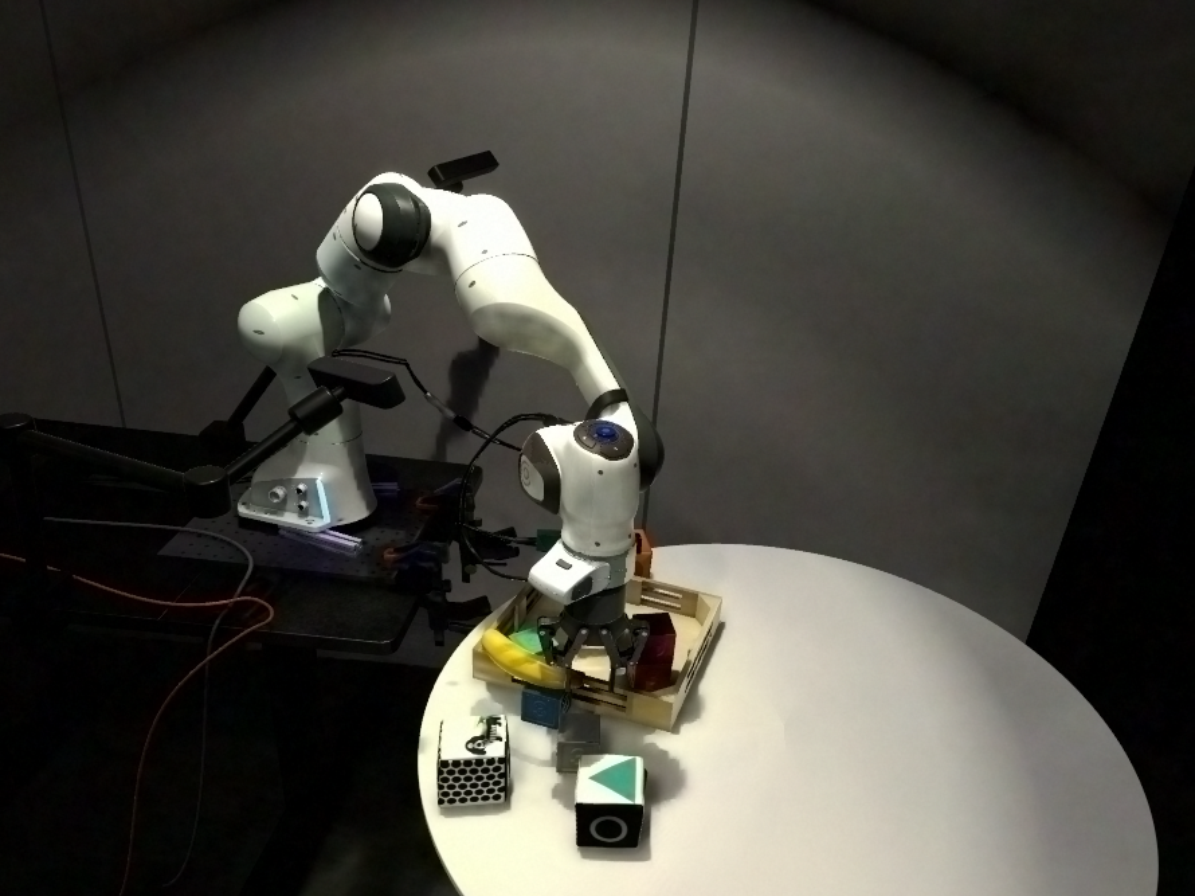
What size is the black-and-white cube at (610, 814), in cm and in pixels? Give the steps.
Physical size ~ 10.5 cm
Edges: (610, 754), (610, 847)
Size in the image = 847 - 754 = 93 px
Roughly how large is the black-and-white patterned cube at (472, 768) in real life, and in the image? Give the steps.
Physical size ~ 10.7 cm
Edges: (470, 716), (475, 805)
Size in the image = sqrt((475 - 470)**2 + (805 - 716)**2) = 89 px
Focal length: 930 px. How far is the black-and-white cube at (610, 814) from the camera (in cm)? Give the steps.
Distance = focal length * physical size / size in the image = 930 * 10.5 / 93 = 105.0 cm
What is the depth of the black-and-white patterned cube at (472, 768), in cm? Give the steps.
Distance = focal length * physical size / size in the image = 930 * 10.7 / 89 = 111.8 cm
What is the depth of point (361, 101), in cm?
212.2
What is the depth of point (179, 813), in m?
1.98
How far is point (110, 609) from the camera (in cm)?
136.6
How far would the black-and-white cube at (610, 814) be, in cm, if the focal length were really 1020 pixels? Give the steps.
Distance = focal length * physical size / size in the image = 1020 * 10.5 / 93 = 115.2 cm
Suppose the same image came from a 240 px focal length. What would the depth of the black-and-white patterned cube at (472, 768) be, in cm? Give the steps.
Distance = focal length * physical size / size in the image = 240 * 10.7 / 89 = 28.9 cm
